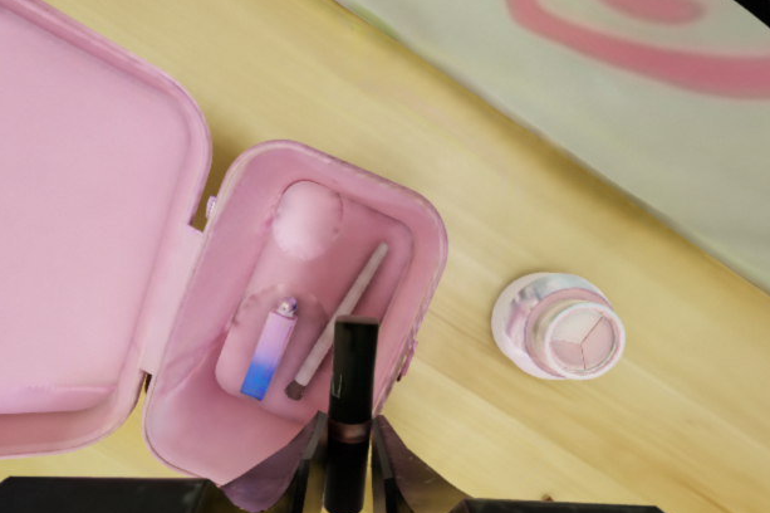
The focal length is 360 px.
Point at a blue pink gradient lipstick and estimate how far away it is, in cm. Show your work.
Location: (256, 385)
Opposite edges: (251, 397), (291, 297)
Size in pixels = √((291 - 251)² + (397 - 297)²) = 108 px
True size ≈ 8.3 cm
Distance from the camera = focal length · true size / size in pixels = 360 · 8.3 / 108 = 27.7 cm
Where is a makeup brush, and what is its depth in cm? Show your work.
Location: (352, 299)
Opposite edges: (289, 398), (389, 247)
Size in pixels = √((389 - 289)² + (398 - 247)²) = 181 px
True size ≈ 13.9 cm
Distance from the camera = focal length · true size / size in pixels = 360 · 13.9 / 181 = 27.6 cm
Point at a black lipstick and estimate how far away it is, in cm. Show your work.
Location: (357, 337)
Opposite edges: (327, 414), (371, 418)
Size in pixels = √((371 - 327)² + (418 - 414)²) = 44 px
True size ≈ 1.7 cm
Distance from the camera = focal length · true size / size in pixels = 360 · 1.7 / 44 = 13.9 cm
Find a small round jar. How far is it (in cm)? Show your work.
Location: (567, 331)
Opposite edges: (570, 378), (585, 300)
Size in pixels = √((585 - 570)² + (378 - 300)²) = 79 px
True size ≈ 4.8 cm
Distance from the camera = focal length · true size / size in pixels = 360 · 4.8 / 79 = 21.9 cm
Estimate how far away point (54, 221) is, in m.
0.17
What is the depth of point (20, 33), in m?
0.14
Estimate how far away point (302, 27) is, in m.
0.25
